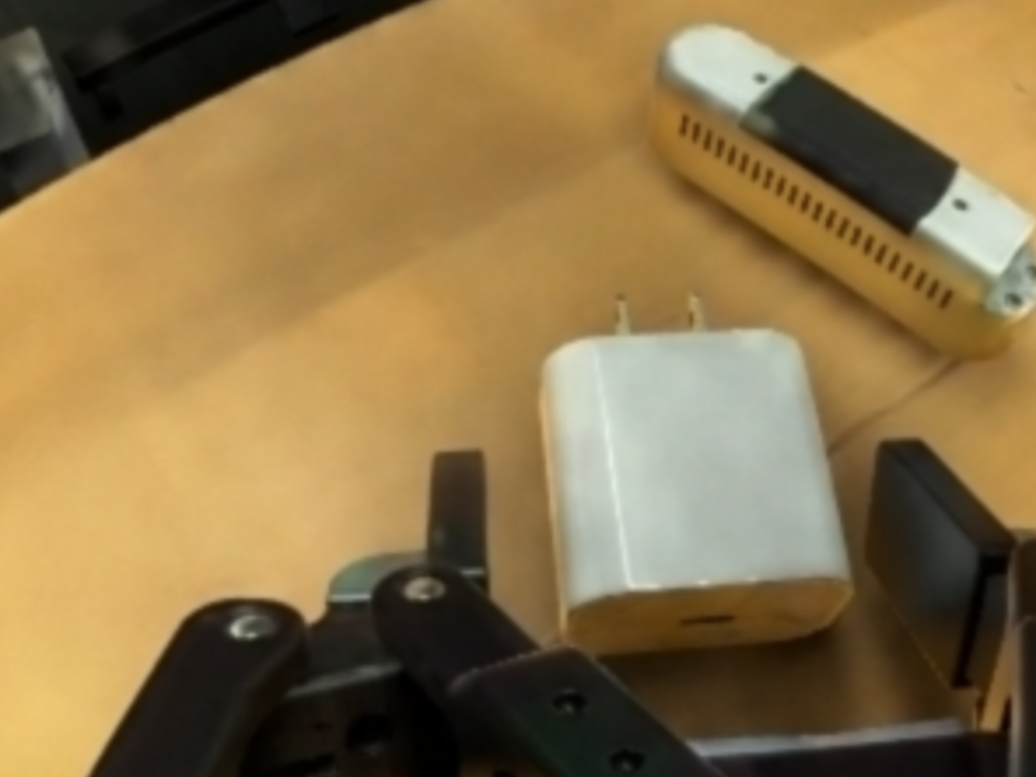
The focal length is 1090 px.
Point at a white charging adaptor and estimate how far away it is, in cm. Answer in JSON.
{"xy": [740, 547], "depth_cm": 14.8}
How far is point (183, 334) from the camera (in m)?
0.194
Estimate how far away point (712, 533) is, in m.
0.148
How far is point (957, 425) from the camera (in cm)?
18.7
